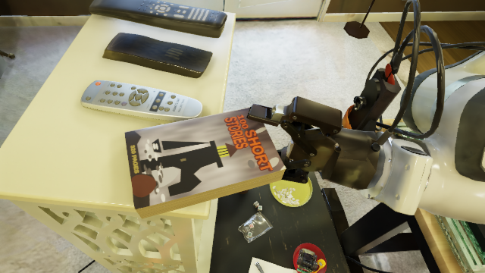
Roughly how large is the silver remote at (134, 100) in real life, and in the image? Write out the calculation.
Physical size ≈ 16.7 cm
Edge pixels: (84, 91), (202, 114)
Size in the image = √((202 − 84)² + (114 − 91)²) = 120 px
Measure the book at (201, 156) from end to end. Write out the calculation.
Physical size ≈ 17.1 cm
Edge pixels: (130, 176), (271, 138)
Size in the image = √((271 − 130)² + (176 − 138)²) = 146 px
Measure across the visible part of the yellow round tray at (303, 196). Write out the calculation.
Physical size ≈ 16.8 cm
Edge pixels: (272, 194), (312, 191)
Size in the image = √((312 − 272)² + (194 − 191)²) = 40 px
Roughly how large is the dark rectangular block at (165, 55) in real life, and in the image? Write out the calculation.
Physical size ≈ 15.7 cm
Edge pixels: (109, 43), (207, 65)
Size in the image = √((207 − 109)² + (65 − 43)²) = 100 px
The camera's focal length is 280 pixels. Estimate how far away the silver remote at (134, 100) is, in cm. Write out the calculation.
Depth = focal length × physical size / size in the image = 280 × 16.7 / 120 = 39.0 cm
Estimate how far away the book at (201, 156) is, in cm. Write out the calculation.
Depth = focal length × physical size / size in the image = 280 × 17.1 / 146 = 32.8 cm
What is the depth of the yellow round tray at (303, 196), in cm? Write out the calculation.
Depth = focal length × physical size / size in the image = 280 × 16.8 / 40 = 117.6 cm
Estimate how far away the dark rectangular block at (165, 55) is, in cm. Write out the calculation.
Depth = focal length × physical size / size in the image = 280 × 15.7 / 100 = 44.0 cm
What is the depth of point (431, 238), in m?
0.792
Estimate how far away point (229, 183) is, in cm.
31.2
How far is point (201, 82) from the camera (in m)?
0.439
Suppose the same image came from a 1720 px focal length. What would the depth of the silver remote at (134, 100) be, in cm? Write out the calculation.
Depth = focal length × physical size / size in the image = 1720 × 16.7 / 120 = 239.4 cm
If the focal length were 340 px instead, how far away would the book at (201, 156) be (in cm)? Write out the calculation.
Depth = focal length × physical size / size in the image = 340 × 17.1 / 146 = 39.8 cm
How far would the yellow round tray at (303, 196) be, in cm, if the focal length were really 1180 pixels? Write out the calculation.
Depth = focal length × physical size / size in the image = 1180 × 16.8 / 40 = 495.6 cm
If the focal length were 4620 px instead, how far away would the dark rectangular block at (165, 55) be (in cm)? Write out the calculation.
Depth = focal length × physical size / size in the image = 4620 × 15.7 / 100 = 725.3 cm
